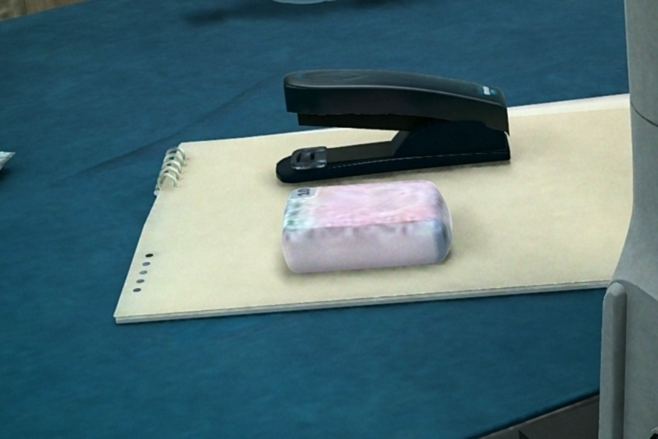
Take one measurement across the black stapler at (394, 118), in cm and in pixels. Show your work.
Actual size ≈ 10.4 cm
Endpoints: (307, 126), (507, 108)
Apparent size = √((507 − 307)² + (126 − 108)²) = 201 px
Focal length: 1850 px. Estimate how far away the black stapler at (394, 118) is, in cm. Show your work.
Distance = focal length × actual size ÷ apparent size = 1850 × 10.4 ÷ 201 = 95.7 cm
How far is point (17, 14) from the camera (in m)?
1.596
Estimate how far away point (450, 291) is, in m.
0.835
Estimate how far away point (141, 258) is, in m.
0.904
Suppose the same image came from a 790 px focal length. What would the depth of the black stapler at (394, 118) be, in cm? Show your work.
Distance = focal length × actual size ÷ apparent size = 790 × 10.4 ÷ 201 = 40.9 cm
